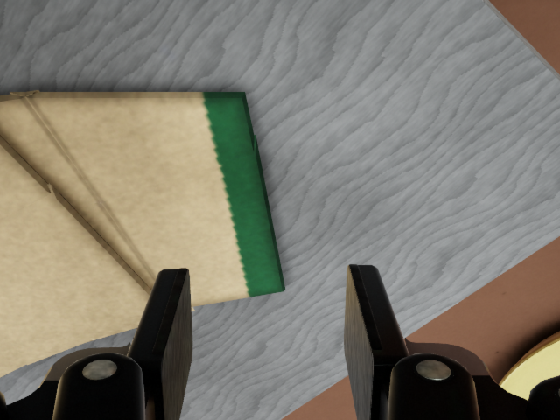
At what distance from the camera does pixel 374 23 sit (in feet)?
0.682

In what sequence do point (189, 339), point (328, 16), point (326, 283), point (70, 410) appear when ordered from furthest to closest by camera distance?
point (326, 283), point (328, 16), point (189, 339), point (70, 410)

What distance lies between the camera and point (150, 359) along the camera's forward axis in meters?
0.103

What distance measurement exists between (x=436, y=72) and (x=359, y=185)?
5.2 cm

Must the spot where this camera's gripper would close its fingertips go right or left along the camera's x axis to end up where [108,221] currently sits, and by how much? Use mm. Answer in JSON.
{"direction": "left", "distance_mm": 64}

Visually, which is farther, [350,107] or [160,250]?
[160,250]

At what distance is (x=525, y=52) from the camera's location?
0.709ft

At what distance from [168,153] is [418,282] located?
0.125 metres

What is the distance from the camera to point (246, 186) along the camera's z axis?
0.243 metres

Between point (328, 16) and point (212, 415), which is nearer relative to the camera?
point (328, 16)

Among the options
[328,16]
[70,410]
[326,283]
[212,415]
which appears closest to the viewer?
[70,410]

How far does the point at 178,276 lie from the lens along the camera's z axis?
0.130 m

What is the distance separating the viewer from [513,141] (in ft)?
0.783

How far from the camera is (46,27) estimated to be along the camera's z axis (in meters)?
0.205

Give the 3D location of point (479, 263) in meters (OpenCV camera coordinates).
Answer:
(0.085, 0.023, 0.278)

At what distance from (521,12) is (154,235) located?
0.210m

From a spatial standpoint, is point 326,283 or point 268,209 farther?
point 326,283

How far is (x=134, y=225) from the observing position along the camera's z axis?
9.96 inches

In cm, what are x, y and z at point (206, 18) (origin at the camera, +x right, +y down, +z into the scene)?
(-2.3, -6.1, 20.5)

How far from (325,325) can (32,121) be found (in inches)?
6.16

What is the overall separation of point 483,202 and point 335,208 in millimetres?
58

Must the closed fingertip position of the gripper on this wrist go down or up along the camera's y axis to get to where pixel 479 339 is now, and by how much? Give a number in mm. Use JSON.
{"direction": "down", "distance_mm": 74}

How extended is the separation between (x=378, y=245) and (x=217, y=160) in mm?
80

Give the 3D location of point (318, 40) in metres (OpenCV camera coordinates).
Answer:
(0.012, -0.055, 0.211)

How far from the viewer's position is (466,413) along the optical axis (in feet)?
0.279

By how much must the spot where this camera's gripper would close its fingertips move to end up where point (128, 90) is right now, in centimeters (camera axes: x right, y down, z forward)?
(-4.9, -6.1, 8.0)

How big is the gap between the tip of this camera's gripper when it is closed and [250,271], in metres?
0.131
